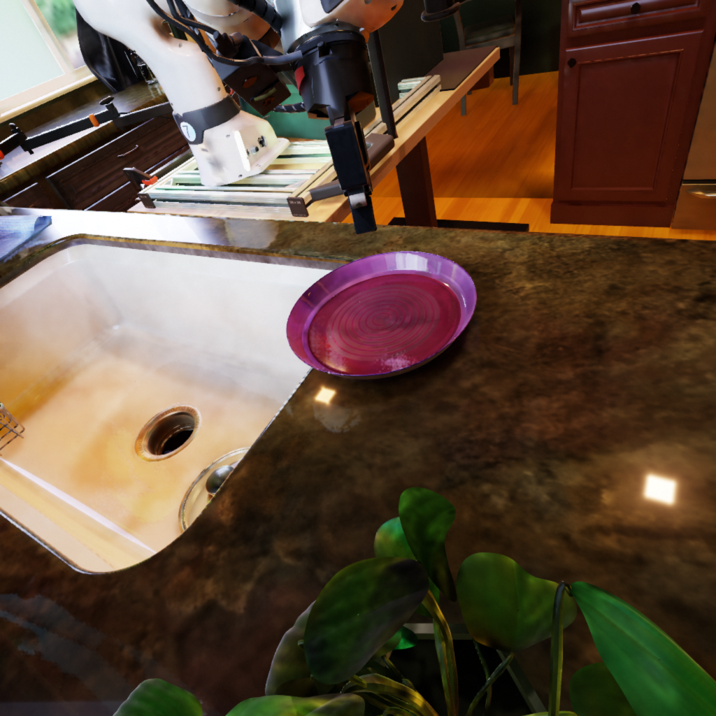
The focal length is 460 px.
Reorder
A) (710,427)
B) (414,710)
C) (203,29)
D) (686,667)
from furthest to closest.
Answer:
1. (203,29)
2. (710,427)
3. (414,710)
4. (686,667)

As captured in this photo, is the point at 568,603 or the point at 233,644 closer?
the point at 568,603

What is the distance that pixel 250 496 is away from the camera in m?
0.351

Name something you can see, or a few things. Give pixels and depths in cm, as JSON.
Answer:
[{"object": "purple plate", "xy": [383, 316], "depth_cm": 45.9}, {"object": "sink drain", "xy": [154, 446], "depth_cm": 78.2}]

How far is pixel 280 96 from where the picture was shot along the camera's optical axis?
51.8 centimetres

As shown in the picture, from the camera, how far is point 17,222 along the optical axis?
93.9 centimetres

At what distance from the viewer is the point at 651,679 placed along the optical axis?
0.116 m

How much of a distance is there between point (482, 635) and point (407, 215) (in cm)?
188.4

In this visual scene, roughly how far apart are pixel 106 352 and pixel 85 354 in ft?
0.145

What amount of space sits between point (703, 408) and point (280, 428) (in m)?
0.313

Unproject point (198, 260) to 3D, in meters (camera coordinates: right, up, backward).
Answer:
(-0.251, 0.154, -0.725)

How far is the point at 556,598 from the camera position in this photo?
13.5 cm

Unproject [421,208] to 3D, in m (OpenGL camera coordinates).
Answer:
(0.256, 0.606, -1.857)

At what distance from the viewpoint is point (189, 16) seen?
1.949 feet

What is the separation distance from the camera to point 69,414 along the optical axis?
83.6 centimetres

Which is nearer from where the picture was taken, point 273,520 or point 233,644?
point 233,644

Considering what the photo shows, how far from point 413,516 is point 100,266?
0.914 meters

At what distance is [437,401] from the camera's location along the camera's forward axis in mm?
373
